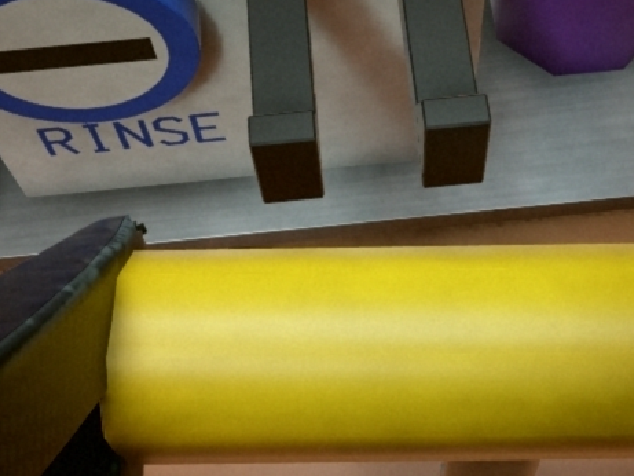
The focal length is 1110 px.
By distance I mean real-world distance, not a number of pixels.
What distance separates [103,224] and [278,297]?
1.9 cm

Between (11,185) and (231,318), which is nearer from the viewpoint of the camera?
(231,318)

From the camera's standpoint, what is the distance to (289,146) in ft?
0.417

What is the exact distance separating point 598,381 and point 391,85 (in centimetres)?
12.4

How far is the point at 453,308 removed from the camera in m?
0.083

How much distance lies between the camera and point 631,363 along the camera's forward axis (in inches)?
3.18

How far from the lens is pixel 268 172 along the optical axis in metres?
0.132

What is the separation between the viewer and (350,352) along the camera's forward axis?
0.269 ft

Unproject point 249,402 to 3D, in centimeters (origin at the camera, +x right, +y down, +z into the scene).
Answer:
(-0.5, 1.2, 8.4)

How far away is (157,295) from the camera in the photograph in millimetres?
85

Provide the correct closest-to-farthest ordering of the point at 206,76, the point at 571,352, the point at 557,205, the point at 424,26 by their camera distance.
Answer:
the point at 571,352
the point at 424,26
the point at 206,76
the point at 557,205

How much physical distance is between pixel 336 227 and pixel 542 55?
0.057 m

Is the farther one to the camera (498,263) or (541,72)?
(541,72)

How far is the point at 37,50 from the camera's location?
0.560 ft

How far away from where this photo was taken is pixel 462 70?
0.137 meters

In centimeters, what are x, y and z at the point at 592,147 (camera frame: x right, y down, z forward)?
(5.6, -1.8, 22.3)

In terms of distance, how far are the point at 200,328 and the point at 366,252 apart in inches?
0.60
